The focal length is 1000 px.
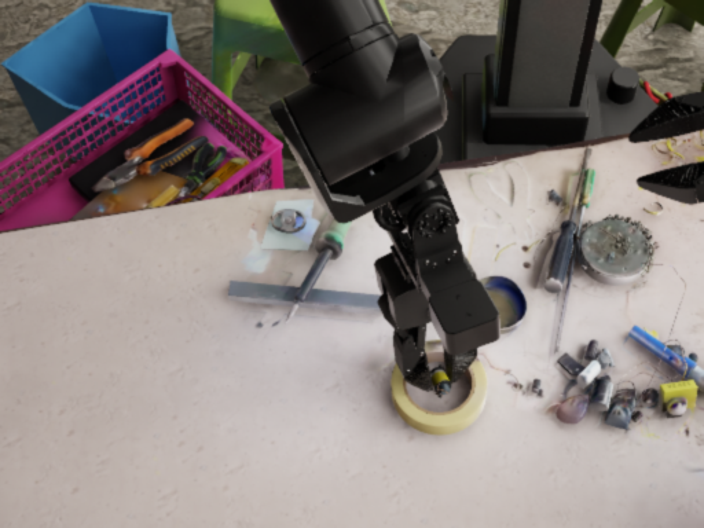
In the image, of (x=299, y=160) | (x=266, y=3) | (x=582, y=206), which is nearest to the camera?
(x=299, y=160)

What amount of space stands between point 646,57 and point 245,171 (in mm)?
1240

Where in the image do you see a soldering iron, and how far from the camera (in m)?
(327,248), 1.105 m

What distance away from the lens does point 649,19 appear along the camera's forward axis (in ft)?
7.78

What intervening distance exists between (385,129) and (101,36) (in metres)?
1.36

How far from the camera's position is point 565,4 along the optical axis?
1517 mm

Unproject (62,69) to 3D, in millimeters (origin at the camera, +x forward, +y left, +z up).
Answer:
(1928, 558, 375)

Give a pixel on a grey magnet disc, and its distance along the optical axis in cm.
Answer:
(612, 244), 109.0 cm

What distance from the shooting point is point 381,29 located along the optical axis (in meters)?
0.74

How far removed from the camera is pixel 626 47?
2.33 meters

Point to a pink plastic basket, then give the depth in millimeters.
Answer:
[47, 205], 1575 millimeters

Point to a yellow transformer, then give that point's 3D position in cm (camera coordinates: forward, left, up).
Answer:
[684, 395], at (99.3, -33.0, -13.0)

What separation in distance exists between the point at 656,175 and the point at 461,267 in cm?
22.5

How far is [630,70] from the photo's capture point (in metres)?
1.83

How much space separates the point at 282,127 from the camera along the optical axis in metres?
0.74

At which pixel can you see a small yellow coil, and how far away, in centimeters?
(440,382), 99.5 centimeters

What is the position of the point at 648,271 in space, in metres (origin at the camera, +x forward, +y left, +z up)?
(1.081, -0.321, -0.008)

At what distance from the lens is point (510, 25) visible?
5.127 ft

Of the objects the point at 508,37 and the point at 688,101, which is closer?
the point at 688,101

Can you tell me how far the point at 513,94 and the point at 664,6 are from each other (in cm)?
76.6

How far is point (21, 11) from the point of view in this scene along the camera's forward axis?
249.4cm

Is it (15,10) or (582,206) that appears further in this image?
(15,10)
